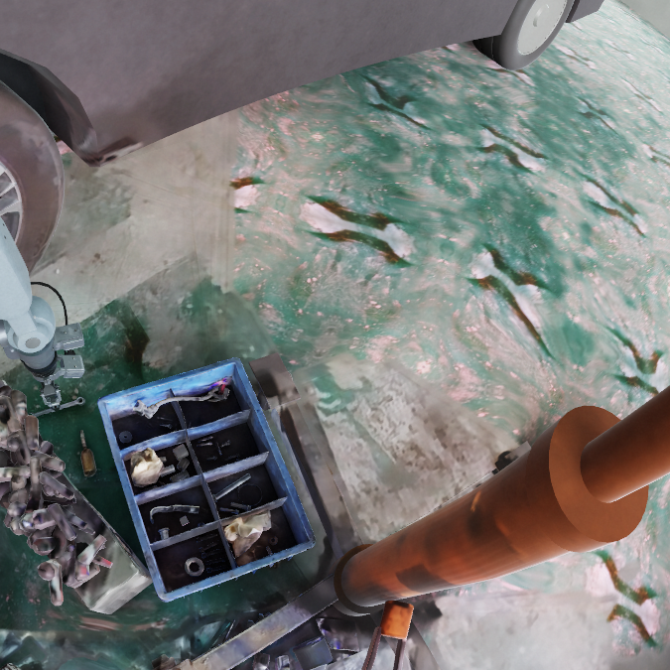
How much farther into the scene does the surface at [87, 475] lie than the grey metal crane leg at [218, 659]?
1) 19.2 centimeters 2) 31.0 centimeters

1)

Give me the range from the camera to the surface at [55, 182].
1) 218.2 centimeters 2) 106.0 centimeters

2)

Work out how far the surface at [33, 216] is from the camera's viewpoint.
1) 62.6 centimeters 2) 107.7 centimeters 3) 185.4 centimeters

2)

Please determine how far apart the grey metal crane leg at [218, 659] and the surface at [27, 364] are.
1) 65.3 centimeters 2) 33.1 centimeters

1)

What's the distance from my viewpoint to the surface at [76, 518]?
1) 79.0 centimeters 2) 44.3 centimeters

1)

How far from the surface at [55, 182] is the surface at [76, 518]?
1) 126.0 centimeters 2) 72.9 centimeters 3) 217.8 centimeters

2)

